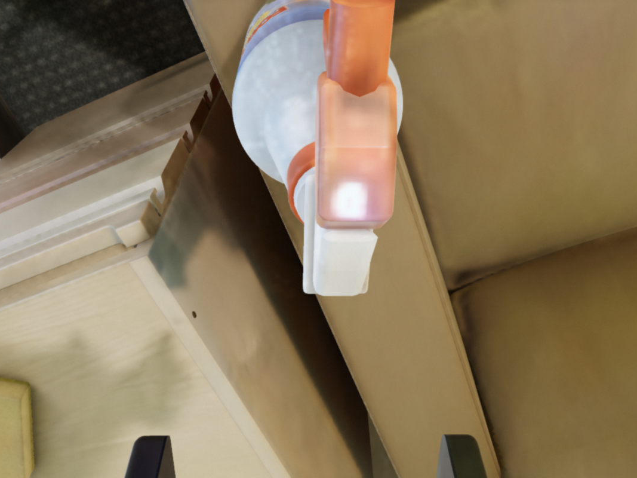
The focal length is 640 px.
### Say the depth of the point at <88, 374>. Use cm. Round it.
The point at <88, 374> sits about 56cm away.

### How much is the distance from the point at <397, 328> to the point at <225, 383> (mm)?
They're about 159mm apart.

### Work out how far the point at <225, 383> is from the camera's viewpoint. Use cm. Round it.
55cm.

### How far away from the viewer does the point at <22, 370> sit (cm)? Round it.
Estimated at 55cm.

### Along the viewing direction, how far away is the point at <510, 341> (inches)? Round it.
30in from the camera.

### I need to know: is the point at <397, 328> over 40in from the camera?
no

